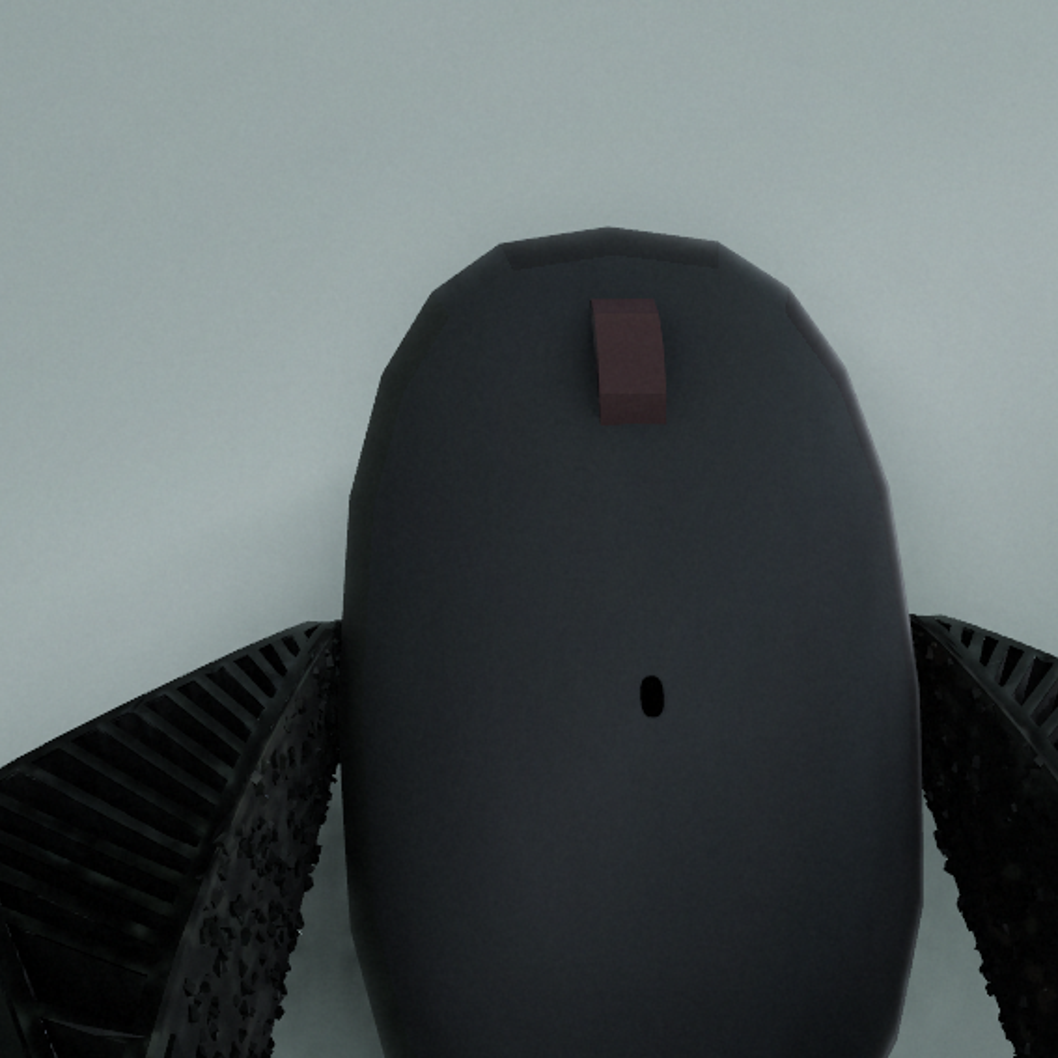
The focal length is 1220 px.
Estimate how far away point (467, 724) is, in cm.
10.6
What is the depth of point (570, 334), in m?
0.122
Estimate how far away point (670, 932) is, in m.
0.098
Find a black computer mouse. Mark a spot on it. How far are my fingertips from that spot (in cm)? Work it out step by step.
Where the fingertips would meet: pixel (619, 616), depth: about 13.8 cm
Black computer mouse: pixel (730, 863), depth: about 10.0 cm
Ahead = object depth - fingertip depth = 10.0 - 13.8 = -3.8 cm
Right of the fingertips: about 0.6 cm
Down from the fingertips: about 1.7 cm
Total distance = sqrt(ahead^2 + right^2 + down^2) = sqrt((-3.8)^2 + 0.6^2 + 1.7^2) = 4.2 cm
